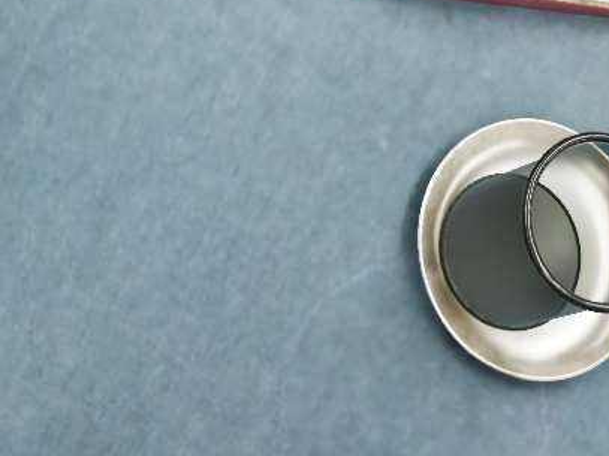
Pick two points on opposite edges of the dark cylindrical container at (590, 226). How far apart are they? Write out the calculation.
Real size ≈ 8.5 cm
Edge pixels: (543, 153), (573, 313)
Size in pixels = √((573 − 543)² + (313 − 153)²) = 163 px
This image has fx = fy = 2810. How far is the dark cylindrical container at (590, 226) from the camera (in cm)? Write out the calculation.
Distance = focal length × real size / size in pixels = 2810 × 8.5 / 163 = 146.5 cm
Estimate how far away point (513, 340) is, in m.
1.48
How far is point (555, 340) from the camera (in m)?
1.50
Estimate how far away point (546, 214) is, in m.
1.50
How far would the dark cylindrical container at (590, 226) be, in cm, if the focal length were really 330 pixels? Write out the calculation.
Distance = focal length × real size / size in pixels = 330 × 8.5 / 163 = 17.2 cm
